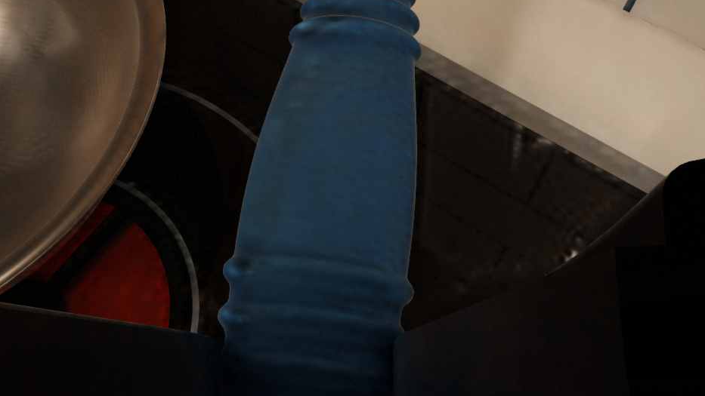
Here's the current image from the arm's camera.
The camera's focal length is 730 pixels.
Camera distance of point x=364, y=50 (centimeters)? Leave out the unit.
9.6

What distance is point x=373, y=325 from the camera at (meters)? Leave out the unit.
0.082

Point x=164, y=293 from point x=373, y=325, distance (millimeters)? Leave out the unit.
60

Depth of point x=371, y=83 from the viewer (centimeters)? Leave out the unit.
9.3

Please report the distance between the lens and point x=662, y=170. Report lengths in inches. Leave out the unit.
5.8

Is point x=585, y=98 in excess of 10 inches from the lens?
no

